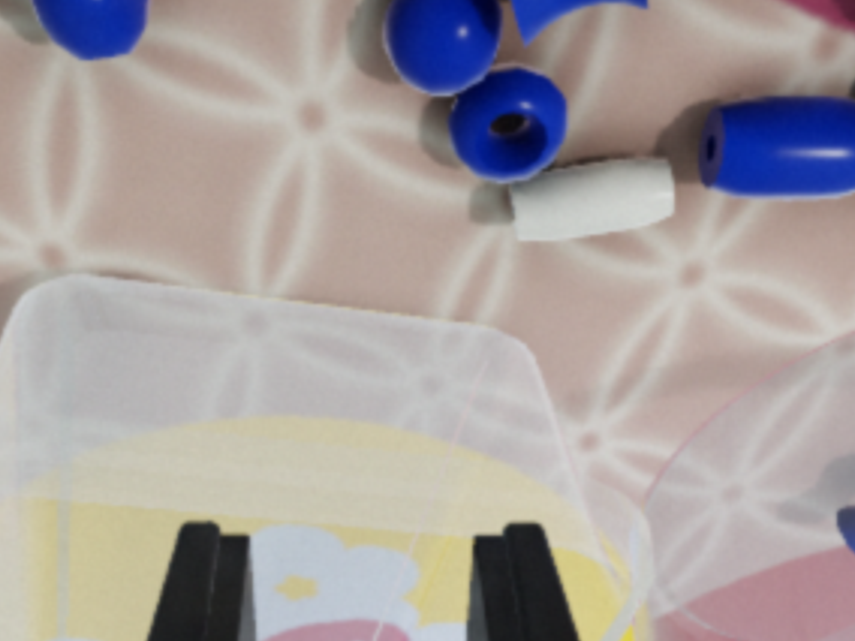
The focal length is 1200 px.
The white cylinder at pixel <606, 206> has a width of 1.0 cm.
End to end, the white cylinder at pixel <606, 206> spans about 2.4 cm.
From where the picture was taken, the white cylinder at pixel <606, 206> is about 18.0 cm away.
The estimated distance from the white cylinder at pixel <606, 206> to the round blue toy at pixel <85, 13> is 7.9 cm.
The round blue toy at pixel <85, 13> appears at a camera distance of 14.7 cm.
